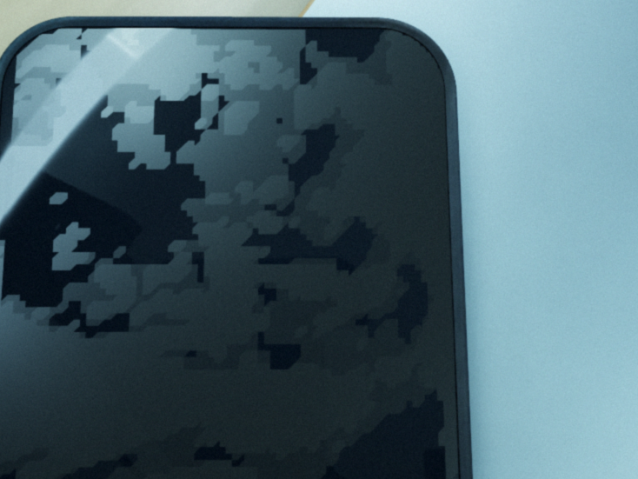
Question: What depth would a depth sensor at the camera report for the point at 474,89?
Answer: about 0.145 meters

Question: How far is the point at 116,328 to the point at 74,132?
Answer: about 0.034 meters

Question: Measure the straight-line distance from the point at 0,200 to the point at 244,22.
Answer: about 0.051 meters

